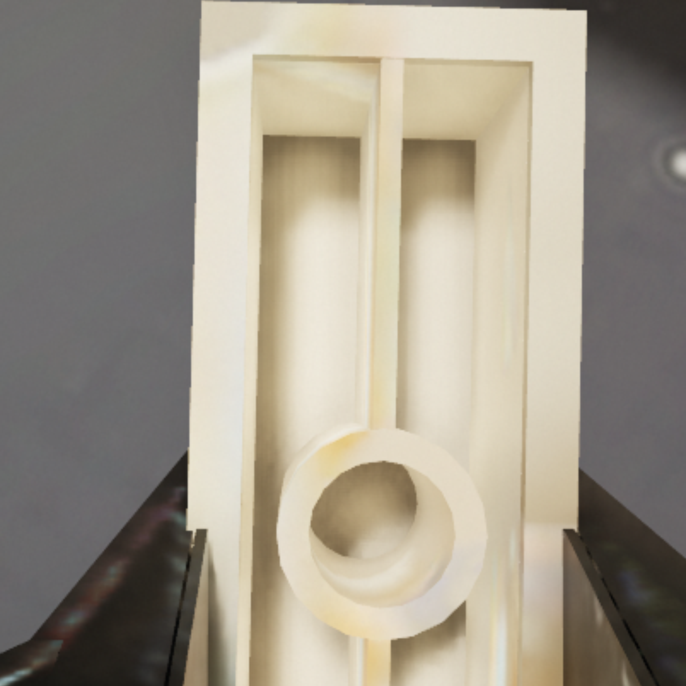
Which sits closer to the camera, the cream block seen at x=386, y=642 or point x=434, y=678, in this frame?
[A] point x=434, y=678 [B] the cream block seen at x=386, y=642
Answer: B
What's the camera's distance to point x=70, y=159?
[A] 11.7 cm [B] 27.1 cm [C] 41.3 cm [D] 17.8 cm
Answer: D
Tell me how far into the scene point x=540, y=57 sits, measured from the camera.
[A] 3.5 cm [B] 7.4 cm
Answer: B
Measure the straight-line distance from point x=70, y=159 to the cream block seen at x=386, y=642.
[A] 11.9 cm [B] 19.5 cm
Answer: A
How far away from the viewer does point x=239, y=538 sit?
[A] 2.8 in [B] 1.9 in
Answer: A
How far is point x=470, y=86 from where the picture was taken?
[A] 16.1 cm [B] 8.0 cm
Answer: B
